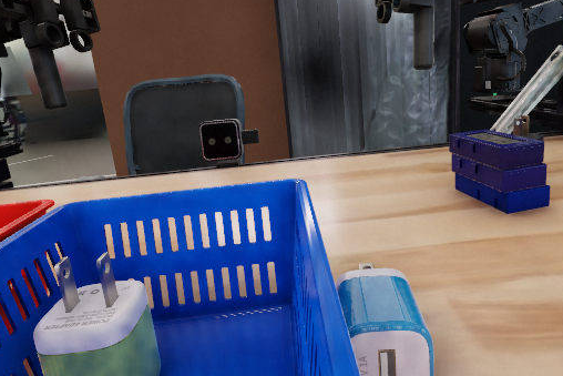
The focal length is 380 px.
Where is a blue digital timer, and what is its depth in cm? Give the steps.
Position in the image: (479, 145)
Opposite edges: (449, 140), (543, 159)
Apparent size = sqrt((543 - 449)**2 + (159 - 140)**2) = 96 px
Actual size ~ 6.5 cm
Depth = focal length * actual size / apparent size = 380 * 6.5 / 96 = 25.7 cm
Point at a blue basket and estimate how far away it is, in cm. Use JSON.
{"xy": [232, 358], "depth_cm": 14.4}
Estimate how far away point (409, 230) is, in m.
0.243
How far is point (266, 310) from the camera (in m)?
0.172
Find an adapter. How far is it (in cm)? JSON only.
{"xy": [93, 346], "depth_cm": 11.3}
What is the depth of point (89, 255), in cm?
16.9
